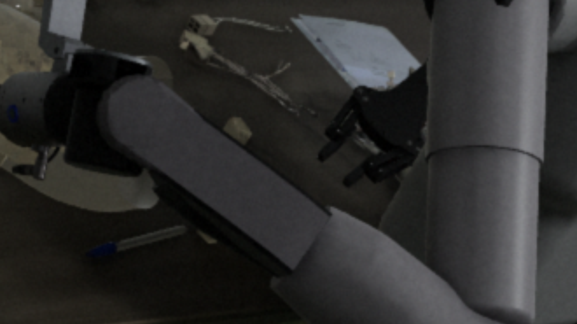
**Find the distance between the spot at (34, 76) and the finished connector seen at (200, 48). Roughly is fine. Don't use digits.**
Three feet

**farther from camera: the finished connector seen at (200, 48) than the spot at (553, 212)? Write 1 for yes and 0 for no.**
1

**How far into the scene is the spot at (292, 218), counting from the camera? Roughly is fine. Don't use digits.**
Eight feet

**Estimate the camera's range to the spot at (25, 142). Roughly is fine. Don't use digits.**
Eight feet

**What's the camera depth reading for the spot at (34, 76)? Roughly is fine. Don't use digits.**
Eight feet

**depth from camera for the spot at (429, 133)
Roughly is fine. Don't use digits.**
Eight feet

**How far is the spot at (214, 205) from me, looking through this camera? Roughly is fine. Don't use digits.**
Eight feet

